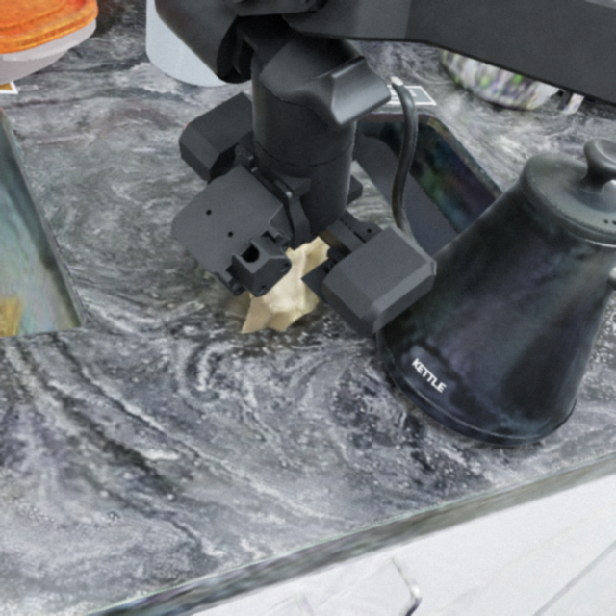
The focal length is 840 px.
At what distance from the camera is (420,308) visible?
0.556 metres

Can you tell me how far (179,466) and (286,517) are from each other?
0.067 m

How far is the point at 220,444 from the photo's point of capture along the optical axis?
494 millimetres

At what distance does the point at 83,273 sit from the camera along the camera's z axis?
554 millimetres

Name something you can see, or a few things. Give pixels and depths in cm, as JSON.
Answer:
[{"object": "black kettle", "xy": [494, 286], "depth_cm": 51.5}]

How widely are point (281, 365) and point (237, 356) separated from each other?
0.030m

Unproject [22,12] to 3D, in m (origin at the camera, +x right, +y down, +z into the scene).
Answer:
(-0.223, -0.232, 0.658)

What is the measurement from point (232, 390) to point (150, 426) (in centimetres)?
6.1

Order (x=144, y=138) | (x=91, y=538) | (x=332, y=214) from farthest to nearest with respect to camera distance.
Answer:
(x=144, y=138), (x=332, y=214), (x=91, y=538)

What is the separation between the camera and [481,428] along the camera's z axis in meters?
0.546

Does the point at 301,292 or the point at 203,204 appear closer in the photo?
the point at 203,204

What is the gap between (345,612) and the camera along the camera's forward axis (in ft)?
2.116

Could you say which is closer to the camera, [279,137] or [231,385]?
[279,137]

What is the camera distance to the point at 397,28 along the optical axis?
0.366 m

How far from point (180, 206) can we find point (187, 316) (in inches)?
4.52

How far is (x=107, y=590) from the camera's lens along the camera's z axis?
410mm

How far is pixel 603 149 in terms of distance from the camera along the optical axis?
0.490 metres

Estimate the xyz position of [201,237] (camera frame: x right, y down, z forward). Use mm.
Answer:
(-61, -40, 479)
